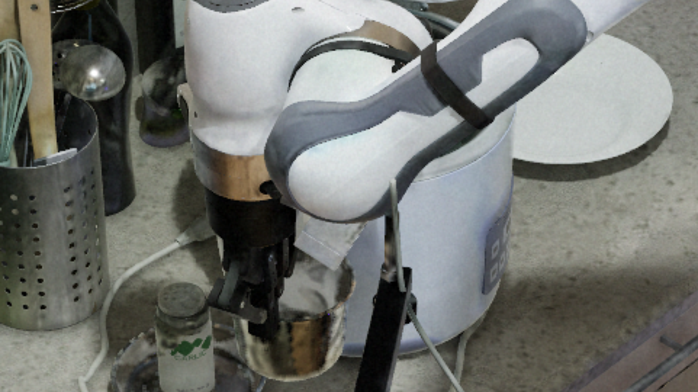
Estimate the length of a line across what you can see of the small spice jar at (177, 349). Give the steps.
True size ≈ 4.8 cm
Opposite edges: (156, 351), (212, 347)
Size in pixels = √((212 - 156)² + (351 - 347)²) = 56 px
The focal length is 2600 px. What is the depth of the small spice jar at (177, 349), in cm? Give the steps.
Depth = focal length · true size / size in pixels = 2600 · 4.8 / 56 = 222.9 cm
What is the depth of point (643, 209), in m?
2.473
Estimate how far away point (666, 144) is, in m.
2.554
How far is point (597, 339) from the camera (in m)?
2.328
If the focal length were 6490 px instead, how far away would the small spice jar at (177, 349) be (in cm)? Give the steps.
Depth = focal length · true size / size in pixels = 6490 · 4.8 / 56 = 556.3 cm
